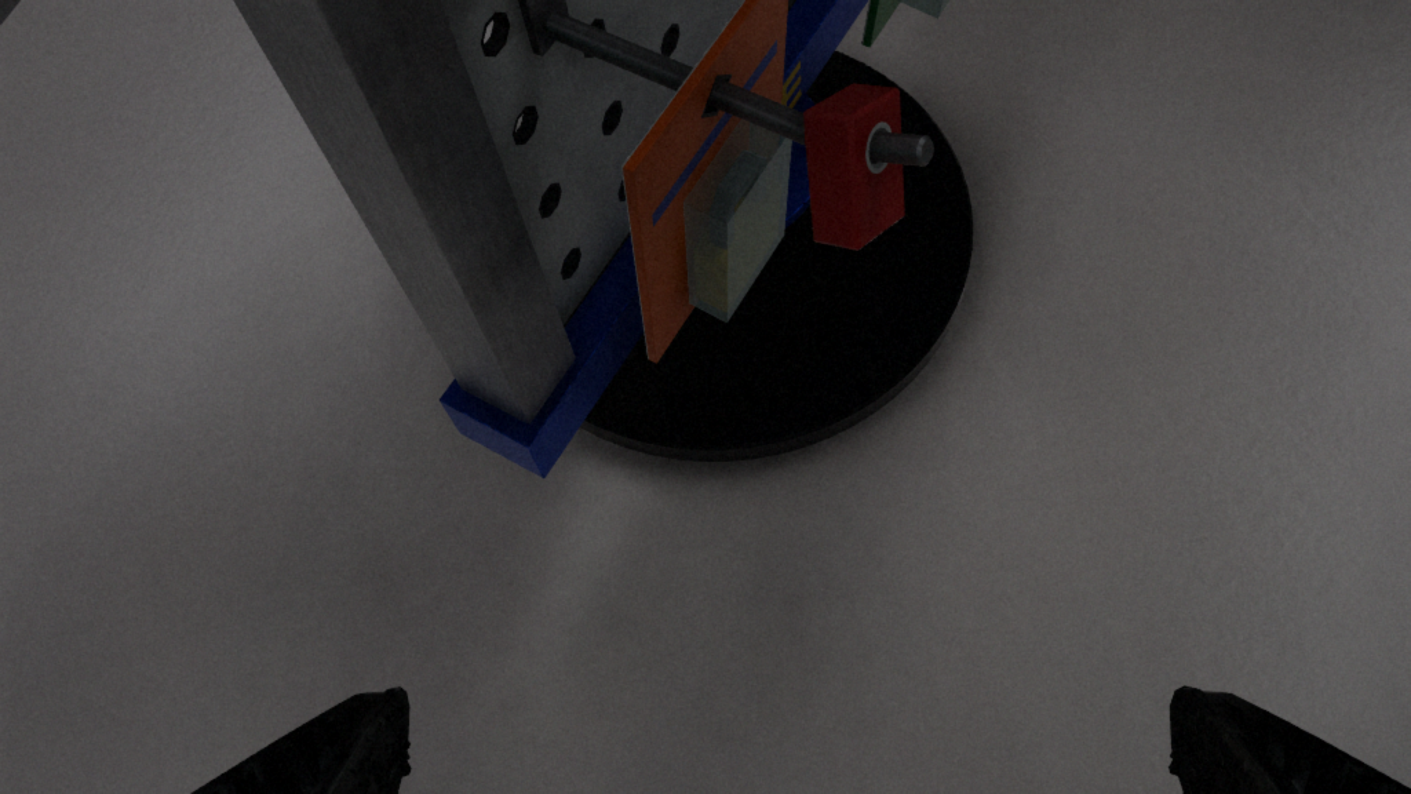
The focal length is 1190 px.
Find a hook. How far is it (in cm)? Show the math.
Position in the image: (555, 26)
Endpoints: (523, 20), (675, 59)
Apparent size = √((675 - 523)² + (59 - 20)²) = 157 px
Actual size ≈ 2.9 cm
Distance = focal length · actual size / apparent size = 1190 · 2.9 / 157 = 22.0 cm
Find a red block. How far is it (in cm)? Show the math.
Position in the image: (839, 204)
Endpoints: (850, 84), (857, 250)
Apparent size = √((857 - 850)² + (250 - 84)²) = 166 px
Actual size ≈ 2.9 cm
Distance = focal length · actual size / apparent size = 1190 · 2.9 / 166 = 20.8 cm
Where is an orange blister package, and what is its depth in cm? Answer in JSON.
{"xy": [695, 201], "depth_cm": 22.4}
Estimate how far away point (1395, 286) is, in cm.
34.2
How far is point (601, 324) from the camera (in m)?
0.29
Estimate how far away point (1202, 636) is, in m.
0.30
